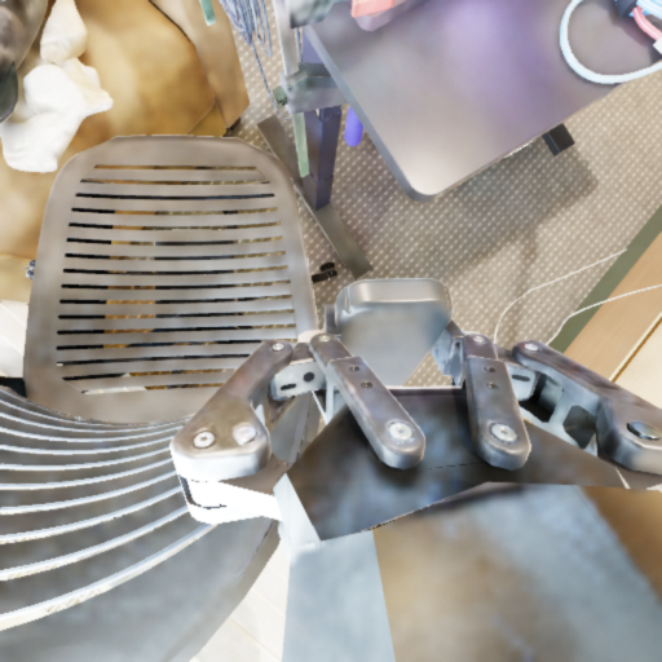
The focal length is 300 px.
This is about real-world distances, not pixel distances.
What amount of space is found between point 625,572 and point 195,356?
2.027 ft

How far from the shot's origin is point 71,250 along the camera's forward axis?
505 millimetres

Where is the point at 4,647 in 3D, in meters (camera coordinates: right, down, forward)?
(-0.146, 0.142, 0.136)

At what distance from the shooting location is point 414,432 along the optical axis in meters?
0.072

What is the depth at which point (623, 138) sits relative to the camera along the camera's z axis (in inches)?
42.59

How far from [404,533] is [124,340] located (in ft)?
2.028

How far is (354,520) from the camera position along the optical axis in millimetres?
60

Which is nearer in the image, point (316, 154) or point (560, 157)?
point (316, 154)

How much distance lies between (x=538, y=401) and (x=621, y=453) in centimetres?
4.5

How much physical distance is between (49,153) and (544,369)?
2.348 ft

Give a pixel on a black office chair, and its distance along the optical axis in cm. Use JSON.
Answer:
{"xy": [133, 451], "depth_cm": 28.0}

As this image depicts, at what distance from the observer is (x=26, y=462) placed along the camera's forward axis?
0.888ft

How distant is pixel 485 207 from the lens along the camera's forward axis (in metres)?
1.024

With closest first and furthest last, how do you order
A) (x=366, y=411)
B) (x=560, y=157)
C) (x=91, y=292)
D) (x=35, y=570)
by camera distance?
1. (x=366, y=411)
2. (x=35, y=570)
3. (x=91, y=292)
4. (x=560, y=157)

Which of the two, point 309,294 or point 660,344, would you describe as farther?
point 660,344

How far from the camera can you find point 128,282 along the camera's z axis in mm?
533

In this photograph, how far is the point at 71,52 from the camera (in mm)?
512

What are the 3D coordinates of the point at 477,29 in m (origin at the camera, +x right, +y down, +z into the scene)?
(0.141, -0.290, 0.291)
